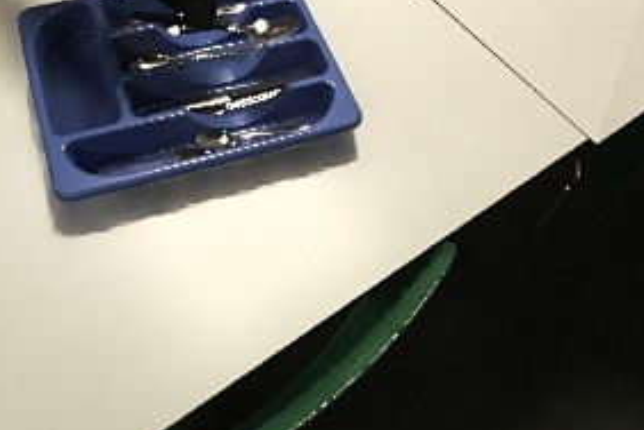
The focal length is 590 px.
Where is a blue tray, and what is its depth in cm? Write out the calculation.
Pixel: (85, 120)
Opposite edges: (34, 109), (326, 45)
Apparent size = sqrt((326 - 34)**2 + (109 - 45)**2) = 299 px
Physical size ~ 34.6 cm
Distance = focal length * physical size / apparent size = 590 * 34.6 / 299 = 68.3 cm
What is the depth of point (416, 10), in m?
0.798
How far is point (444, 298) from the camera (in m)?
1.394
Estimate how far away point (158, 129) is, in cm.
65.3
